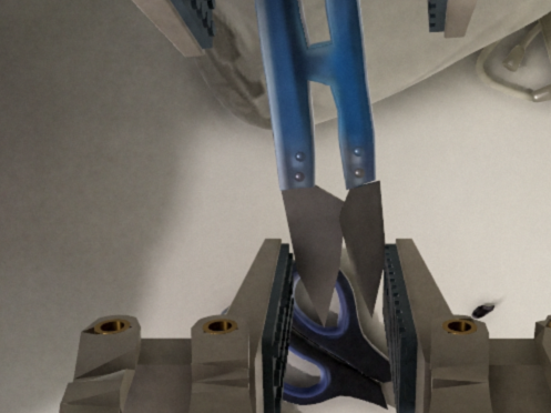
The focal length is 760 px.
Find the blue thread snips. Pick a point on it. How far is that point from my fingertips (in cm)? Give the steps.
Where the fingertips would meet: at (338, 280), depth ~ 19.2 cm
Blue thread snips: at (291, 60), depth ~ 17.1 cm
Ahead = object depth - fingertip depth = 17.1 - 19.2 = -2.1 cm
Right of the fingertips ~ -1.1 cm
Down from the fingertips ~ -5.1 cm
Total distance = sqrt(ahead**2 + right**2 + down**2) = sqrt((-2.1)**2 + (-1.1)**2 + (-5.1)**2) = 5.6 cm
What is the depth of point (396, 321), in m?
0.15
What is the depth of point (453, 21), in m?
0.15
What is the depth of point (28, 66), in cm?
38.7
